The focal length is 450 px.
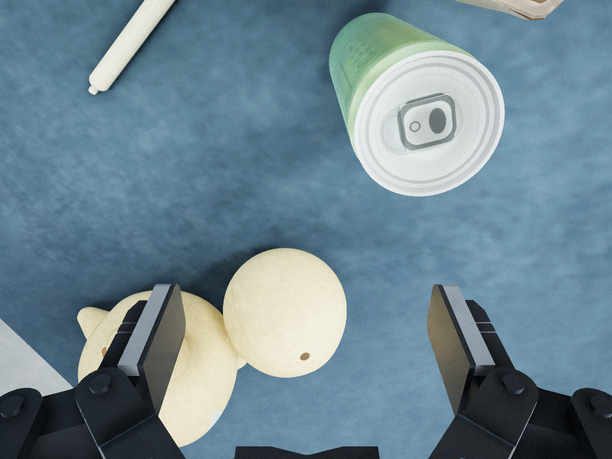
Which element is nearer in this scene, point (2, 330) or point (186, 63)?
point (186, 63)

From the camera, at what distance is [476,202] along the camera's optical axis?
33.8cm

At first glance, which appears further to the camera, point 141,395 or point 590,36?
point 590,36

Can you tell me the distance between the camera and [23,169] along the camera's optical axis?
1.044 ft

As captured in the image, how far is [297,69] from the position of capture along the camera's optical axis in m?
0.286

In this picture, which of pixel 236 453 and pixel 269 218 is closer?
pixel 236 453

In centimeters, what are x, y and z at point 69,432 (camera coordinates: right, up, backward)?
(-5.6, -4.8, -10.6)

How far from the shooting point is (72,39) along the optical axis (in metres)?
0.275

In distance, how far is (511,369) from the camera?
0.114 m

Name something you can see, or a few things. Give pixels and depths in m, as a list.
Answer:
- slender cream cylinder (150, 18): 0.259 m
- green drink can (403, 95): 0.155 m

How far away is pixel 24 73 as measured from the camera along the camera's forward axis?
0.934ft

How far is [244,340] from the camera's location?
0.296 m

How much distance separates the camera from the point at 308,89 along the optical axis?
293 mm

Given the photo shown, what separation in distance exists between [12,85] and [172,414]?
9.31 inches

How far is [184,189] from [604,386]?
0.449 metres

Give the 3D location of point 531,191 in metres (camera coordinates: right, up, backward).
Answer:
(0.169, 0.028, -0.334)

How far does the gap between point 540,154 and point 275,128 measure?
0.190m

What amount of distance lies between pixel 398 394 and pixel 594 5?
360 mm
